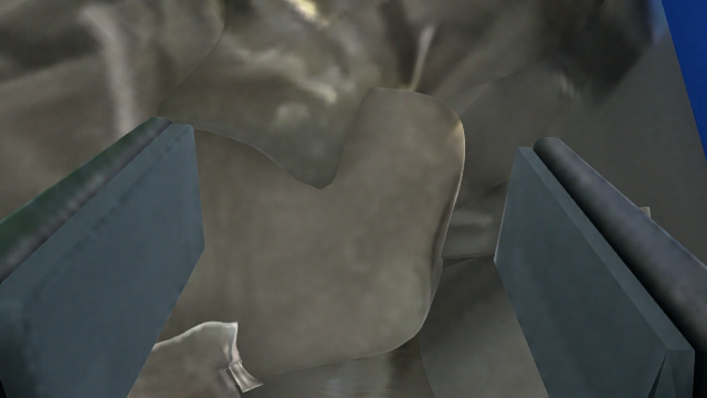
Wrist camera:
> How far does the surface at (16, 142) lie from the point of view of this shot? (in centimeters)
Approximately 24.3cm.
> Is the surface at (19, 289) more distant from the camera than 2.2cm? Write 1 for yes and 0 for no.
1
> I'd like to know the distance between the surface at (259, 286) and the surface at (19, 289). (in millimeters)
It's about 246mm.
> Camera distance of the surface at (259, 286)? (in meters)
Close to 0.280m.
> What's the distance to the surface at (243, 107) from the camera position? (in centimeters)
Somewhere near 23.7cm.
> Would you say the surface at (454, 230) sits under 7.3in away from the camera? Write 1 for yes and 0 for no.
0
